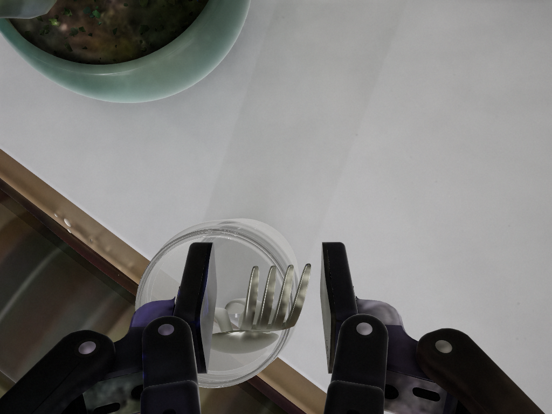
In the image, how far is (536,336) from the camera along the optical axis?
36.8 centimetres

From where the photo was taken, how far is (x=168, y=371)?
0.13 m

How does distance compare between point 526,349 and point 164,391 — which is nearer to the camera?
point 164,391

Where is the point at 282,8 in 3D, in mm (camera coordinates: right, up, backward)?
(4, 132, -375)

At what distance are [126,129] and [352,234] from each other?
0.17 metres

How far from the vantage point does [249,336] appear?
220mm

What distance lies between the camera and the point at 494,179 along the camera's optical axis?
369 mm

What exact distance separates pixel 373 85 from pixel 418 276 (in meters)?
0.13

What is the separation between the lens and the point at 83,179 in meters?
0.38

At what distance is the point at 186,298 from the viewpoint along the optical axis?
0.15 meters

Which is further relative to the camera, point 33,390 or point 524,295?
point 524,295

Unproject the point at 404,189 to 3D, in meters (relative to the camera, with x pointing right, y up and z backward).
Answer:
(0.085, 0.012, -0.371)

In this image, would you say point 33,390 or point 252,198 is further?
point 252,198

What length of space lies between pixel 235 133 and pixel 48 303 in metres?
0.20

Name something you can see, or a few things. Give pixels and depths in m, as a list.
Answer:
- silver spoon [247,341]: 0.224 m
- silver fork [263,315]: 0.201 m

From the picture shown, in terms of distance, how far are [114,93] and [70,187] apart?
0.367 feet

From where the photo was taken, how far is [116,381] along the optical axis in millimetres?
135

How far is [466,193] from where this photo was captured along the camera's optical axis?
370 millimetres
